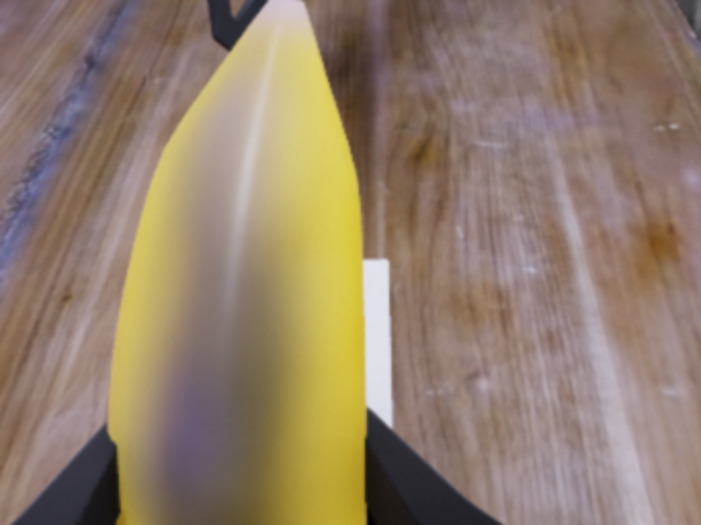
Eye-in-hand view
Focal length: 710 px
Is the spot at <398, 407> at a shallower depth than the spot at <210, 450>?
no
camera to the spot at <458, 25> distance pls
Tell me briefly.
Looking through the camera, the spot at <458, 25> is about 58.6 centimetres away.
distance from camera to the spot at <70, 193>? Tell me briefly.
Relative to the camera, the spot at <70, 193> sits at a depth of 49.4 centimetres.
